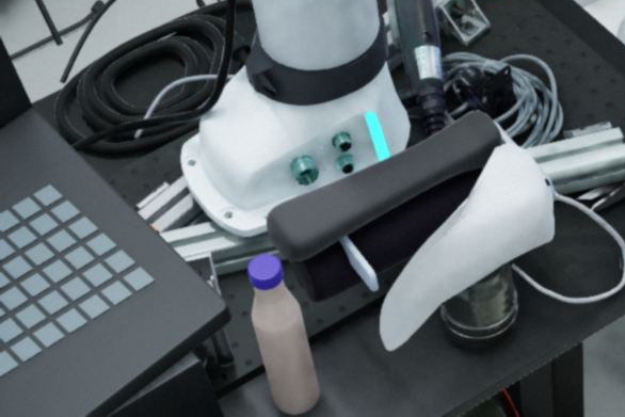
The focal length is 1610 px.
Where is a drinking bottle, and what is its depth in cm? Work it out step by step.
Position in the image: (272, 300)
Endpoints: (257, 340), (304, 328)
Size in the image = sqrt((304 - 257)^2 + (340 - 328)^2) = 49 px
True size: about 4.1 cm
Depth = focal length * true size / size in the image = 1610 * 4.1 / 49 = 134.7 cm
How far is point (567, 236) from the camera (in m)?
1.551
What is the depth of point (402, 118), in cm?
155.3
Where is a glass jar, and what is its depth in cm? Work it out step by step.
Position in the image: (484, 320)
Endpoints: (450, 336), (517, 294)
Size in the image = sqrt((517 - 450)^2 + (336 - 294)^2) = 79 px
True size: about 7.3 cm
Depth = focal length * true size / size in the image = 1610 * 7.3 / 79 = 148.8 cm
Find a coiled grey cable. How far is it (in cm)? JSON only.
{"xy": [525, 103], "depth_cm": 163.4}
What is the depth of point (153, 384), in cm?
134.8
